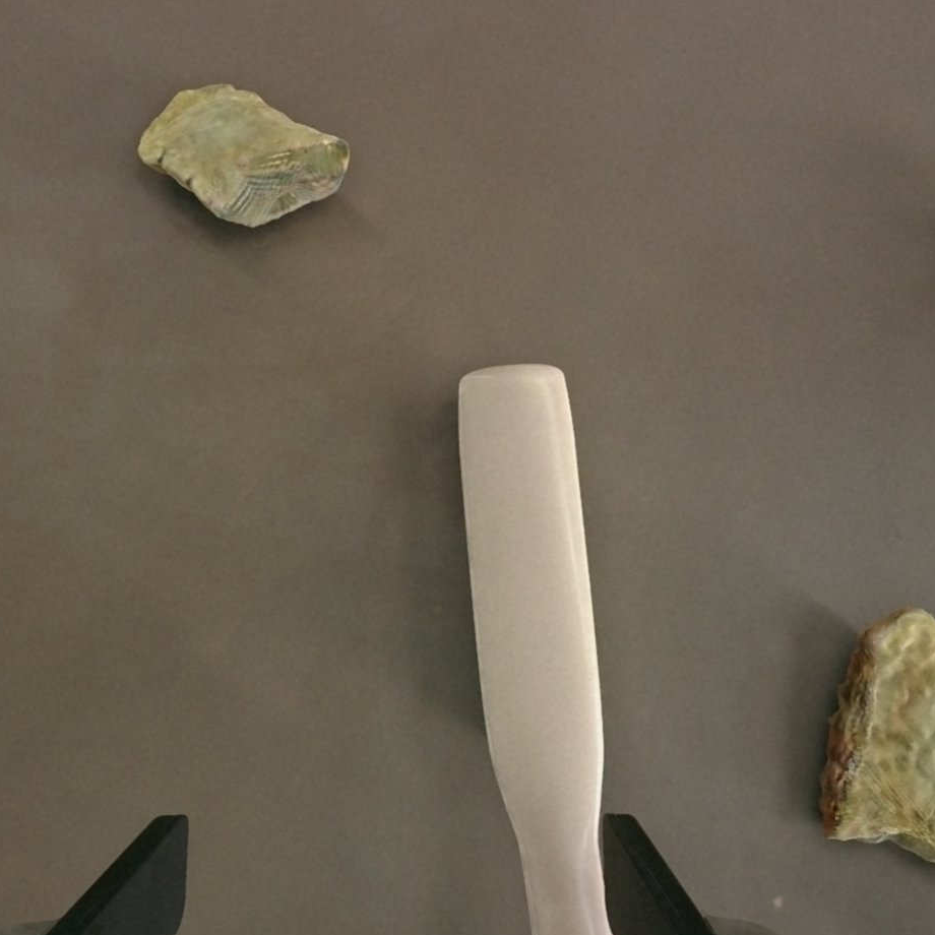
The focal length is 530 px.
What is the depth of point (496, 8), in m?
0.26
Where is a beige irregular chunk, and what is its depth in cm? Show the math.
Location: (286, 174)
Opposite edges: (160, 114), (320, 199)
Size in pixels = √((320 − 160)² + (199 − 114)²) = 181 px
Real size ≈ 7.8 cm
Distance = focal length × real size / size in pixels = 530 × 7.8 / 181 = 22.8 cm
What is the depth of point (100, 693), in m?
0.21
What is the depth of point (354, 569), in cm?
22.1
